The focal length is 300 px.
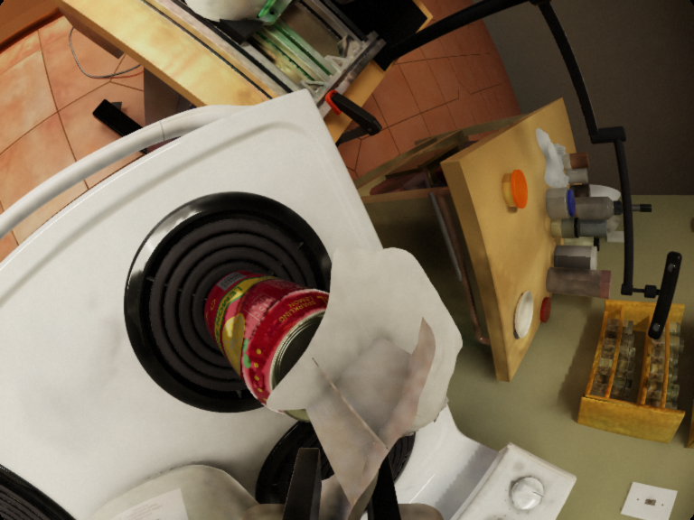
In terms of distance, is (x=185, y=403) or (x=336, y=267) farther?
(x=185, y=403)

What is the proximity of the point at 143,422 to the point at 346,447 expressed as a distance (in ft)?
0.695

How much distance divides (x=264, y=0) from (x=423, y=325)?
0.432 metres

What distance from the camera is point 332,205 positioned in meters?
0.280

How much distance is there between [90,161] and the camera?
19.1 cm

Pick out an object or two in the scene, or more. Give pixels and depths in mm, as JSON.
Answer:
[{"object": "tall cylindrical container", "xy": [594, 282], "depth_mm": 587}, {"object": "white curved rail", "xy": [64, 183], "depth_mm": 180}, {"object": "control knob", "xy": [520, 496], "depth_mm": 273}, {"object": "small white dish", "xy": [522, 319], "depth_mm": 592}]

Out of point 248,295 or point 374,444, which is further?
point 248,295

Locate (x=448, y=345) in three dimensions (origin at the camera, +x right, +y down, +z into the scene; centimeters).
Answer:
(5.0, 4.2, 13.7)

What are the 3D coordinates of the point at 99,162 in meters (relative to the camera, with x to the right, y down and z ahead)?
(-0.232, -0.091, 0.200)

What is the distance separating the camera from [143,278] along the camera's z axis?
0.591 ft

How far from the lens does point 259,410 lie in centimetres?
24.3

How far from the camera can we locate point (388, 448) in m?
0.060

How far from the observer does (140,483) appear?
16.2 centimetres

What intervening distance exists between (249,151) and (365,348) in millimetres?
191

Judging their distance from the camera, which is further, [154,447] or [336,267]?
[154,447]

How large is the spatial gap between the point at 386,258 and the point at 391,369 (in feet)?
0.160

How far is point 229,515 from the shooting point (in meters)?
0.143

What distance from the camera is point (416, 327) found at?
0.429 feet
